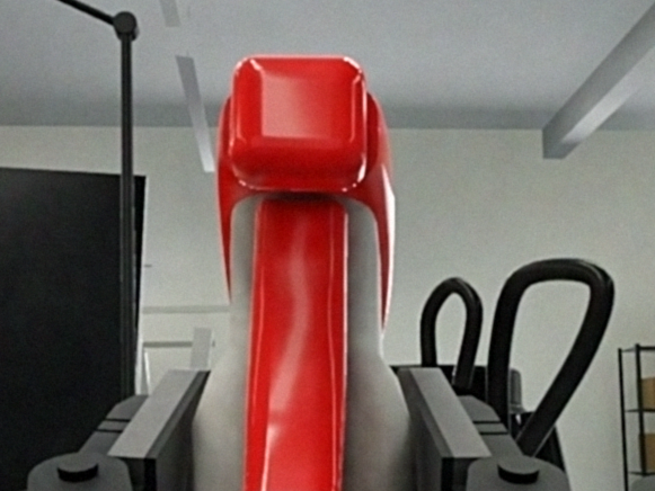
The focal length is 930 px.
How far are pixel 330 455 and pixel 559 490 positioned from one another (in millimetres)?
28

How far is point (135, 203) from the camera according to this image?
936mm

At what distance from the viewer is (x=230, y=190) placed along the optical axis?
4.80 inches

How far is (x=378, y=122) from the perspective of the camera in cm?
11.7

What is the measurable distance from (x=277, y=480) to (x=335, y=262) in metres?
0.029

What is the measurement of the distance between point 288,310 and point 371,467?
0.028 meters

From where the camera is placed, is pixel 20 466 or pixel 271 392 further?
pixel 20 466

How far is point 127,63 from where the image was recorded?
953mm

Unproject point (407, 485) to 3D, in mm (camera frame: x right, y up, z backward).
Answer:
(11, -34, -130)

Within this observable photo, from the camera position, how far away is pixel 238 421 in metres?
0.127

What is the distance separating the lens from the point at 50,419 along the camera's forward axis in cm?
86.9

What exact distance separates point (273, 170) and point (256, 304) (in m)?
0.018

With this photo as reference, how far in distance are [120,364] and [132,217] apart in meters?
0.147

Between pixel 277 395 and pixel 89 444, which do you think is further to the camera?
pixel 89 444

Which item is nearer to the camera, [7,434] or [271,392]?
[271,392]

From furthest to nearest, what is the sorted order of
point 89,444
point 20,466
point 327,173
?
point 20,466 > point 89,444 > point 327,173

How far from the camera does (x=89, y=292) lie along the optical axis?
2.965ft

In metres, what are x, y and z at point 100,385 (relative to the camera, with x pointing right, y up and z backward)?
(-0.221, -0.137, -0.889)

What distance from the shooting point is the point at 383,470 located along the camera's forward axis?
0.416ft

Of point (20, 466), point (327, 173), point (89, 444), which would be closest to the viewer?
point (327, 173)

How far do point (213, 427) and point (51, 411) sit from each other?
2.604 feet

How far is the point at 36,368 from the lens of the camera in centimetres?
87.5

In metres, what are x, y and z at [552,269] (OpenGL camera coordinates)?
(0.058, -0.006, -0.241)
